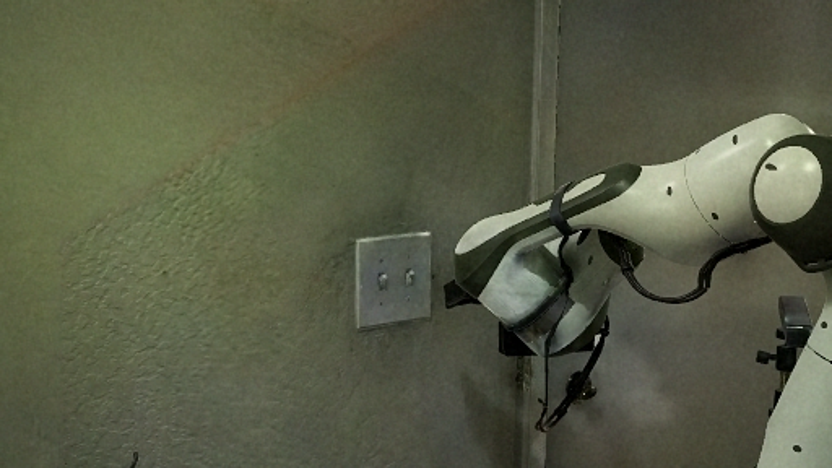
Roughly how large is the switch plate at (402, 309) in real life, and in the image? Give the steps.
Actual size ~ 12.4 cm
Opposite edges: (393, 236), (393, 323)
Apparent size = 323 - 236 = 87 px
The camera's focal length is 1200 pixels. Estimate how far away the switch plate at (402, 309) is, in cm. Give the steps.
Depth = focal length * actual size / apparent size = 1200 * 12.4 / 87 = 171.0 cm
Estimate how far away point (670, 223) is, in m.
1.181
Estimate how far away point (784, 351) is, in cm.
154.6
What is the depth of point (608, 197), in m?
1.213
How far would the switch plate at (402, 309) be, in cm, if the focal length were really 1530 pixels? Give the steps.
Depth = focal length * actual size / apparent size = 1530 * 12.4 / 87 = 218.1 cm
